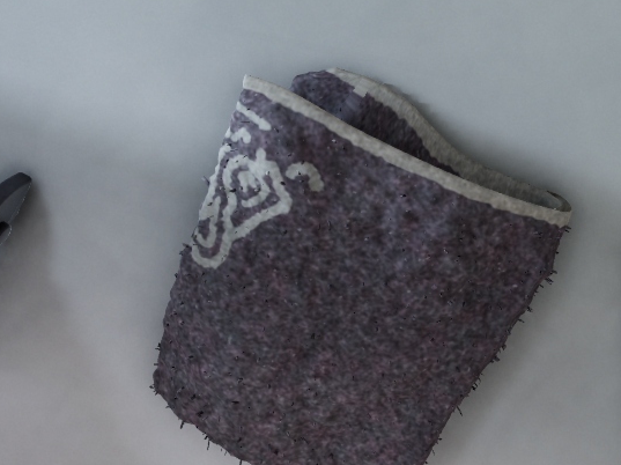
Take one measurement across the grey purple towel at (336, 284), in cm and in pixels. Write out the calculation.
True span ≈ 15.1 cm
Opposite edges: (196, 226), (497, 352)
Span in pixels = sqrt((497 - 196)^2 + (352 - 226)^2) = 326 px
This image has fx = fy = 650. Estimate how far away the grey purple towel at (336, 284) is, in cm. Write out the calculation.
Distance = focal length * true span / span in pixels = 650 * 15.1 / 326 = 30.1 cm
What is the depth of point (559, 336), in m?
0.347
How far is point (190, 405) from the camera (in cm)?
32.2
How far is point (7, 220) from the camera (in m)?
0.322
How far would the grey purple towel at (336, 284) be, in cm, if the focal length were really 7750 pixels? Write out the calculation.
Distance = focal length * true span / span in pixels = 7750 * 15.1 / 326 = 359.0 cm
